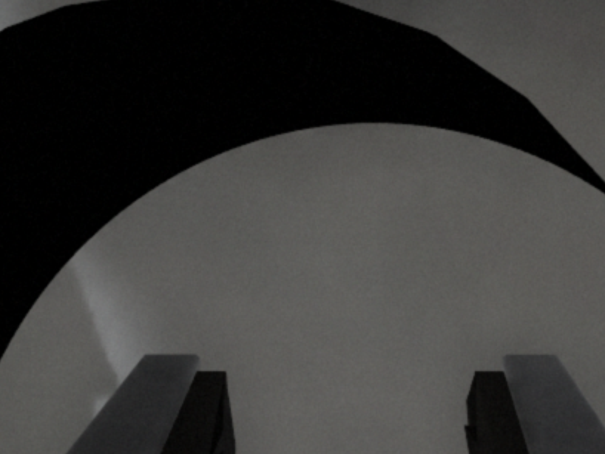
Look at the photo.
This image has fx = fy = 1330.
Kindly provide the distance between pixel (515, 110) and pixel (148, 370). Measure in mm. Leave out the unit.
74
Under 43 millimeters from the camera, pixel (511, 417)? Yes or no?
No.
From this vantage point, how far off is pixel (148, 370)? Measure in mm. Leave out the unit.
90
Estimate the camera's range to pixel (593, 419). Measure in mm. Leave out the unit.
79
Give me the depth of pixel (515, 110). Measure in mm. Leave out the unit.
18
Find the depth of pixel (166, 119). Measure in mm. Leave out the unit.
18
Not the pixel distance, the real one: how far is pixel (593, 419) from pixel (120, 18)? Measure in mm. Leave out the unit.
66
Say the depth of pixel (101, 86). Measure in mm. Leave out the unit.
18
